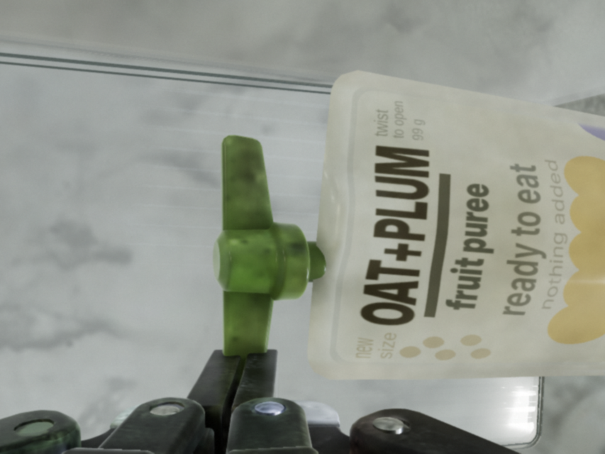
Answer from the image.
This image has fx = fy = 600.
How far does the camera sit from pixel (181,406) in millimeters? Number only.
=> 96
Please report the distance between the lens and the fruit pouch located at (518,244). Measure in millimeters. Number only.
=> 134
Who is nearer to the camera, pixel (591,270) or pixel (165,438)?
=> pixel (165,438)
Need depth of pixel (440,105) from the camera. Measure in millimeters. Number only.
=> 140
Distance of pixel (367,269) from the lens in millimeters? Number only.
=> 134
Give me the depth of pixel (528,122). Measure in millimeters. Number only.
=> 145
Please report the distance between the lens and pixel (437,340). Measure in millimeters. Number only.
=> 138
